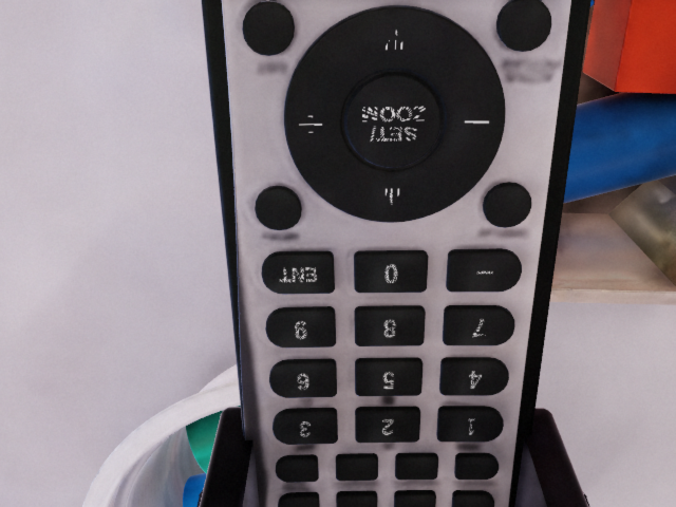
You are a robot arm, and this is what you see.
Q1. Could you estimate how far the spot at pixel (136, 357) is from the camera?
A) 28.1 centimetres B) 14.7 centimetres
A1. A) 28.1 centimetres

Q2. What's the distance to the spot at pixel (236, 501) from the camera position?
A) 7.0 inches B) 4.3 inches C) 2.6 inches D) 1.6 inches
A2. B) 4.3 inches

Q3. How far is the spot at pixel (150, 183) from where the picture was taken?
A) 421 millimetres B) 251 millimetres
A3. B) 251 millimetres

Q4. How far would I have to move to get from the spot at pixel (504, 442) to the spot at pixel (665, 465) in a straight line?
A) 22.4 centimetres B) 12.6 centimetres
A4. A) 22.4 centimetres

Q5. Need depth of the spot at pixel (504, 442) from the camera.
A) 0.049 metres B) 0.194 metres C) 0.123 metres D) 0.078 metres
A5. C) 0.123 metres

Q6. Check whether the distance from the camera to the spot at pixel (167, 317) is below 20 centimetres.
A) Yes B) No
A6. B) No

